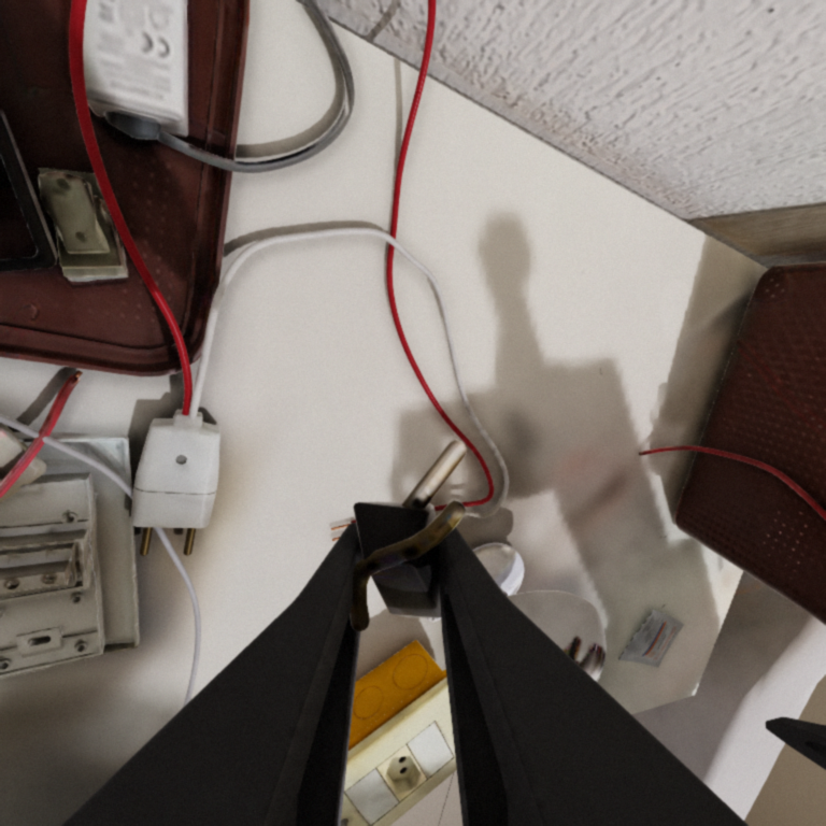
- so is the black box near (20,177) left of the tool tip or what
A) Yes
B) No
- A
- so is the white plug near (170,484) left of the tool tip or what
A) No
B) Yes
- B
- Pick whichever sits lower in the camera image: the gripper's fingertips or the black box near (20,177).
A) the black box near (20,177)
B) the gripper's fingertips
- B
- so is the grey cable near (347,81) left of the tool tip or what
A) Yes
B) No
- A
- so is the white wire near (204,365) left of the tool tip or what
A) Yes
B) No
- A
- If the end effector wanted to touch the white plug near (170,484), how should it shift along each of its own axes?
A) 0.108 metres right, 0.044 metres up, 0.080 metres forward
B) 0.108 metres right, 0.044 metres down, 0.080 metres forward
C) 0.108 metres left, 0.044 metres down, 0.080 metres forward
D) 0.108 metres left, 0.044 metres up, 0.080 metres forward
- C
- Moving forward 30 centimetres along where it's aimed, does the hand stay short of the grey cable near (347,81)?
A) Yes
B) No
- B
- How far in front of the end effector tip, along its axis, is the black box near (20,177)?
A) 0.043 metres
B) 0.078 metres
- B
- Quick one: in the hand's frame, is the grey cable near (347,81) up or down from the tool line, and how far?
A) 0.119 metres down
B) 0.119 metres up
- B
